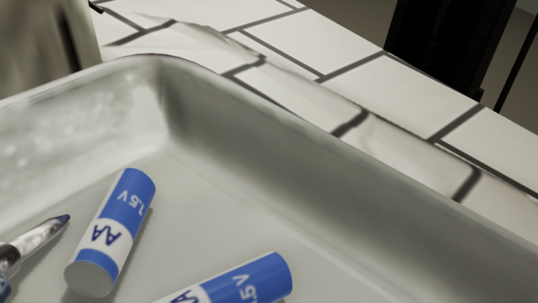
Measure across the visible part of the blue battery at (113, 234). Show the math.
Actual size ≈ 1.4 cm
Endpoints: (91, 222), (132, 244)
Size in pixels = √((132 - 91)² + (244 - 222)²) = 47 px
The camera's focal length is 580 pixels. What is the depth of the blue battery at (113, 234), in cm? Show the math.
Depth = focal length · actual size / size in pixels = 580 · 1.4 / 47 = 17.3 cm
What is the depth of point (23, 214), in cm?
19.0
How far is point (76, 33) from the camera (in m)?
0.247
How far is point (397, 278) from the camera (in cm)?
19.0
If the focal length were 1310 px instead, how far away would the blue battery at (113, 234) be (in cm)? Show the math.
Depth = focal length · actual size / size in pixels = 1310 · 1.4 / 47 = 39.0 cm
